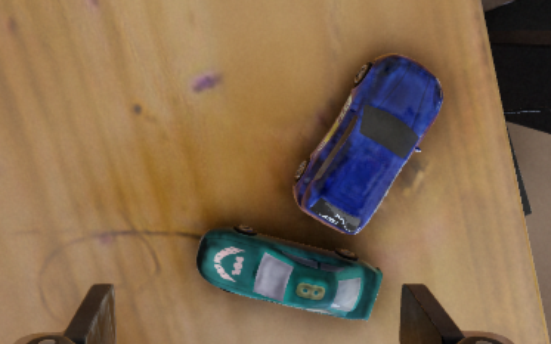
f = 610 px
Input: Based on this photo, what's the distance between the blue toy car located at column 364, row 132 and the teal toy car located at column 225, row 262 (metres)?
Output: 0.07 metres
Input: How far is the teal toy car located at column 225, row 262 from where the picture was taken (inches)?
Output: 9 inches
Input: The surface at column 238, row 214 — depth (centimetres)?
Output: 24 centimetres
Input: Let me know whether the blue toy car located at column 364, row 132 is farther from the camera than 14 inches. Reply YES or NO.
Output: NO
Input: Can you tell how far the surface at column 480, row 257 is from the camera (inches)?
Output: 10 inches
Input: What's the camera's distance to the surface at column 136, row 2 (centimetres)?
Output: 22 centimetres
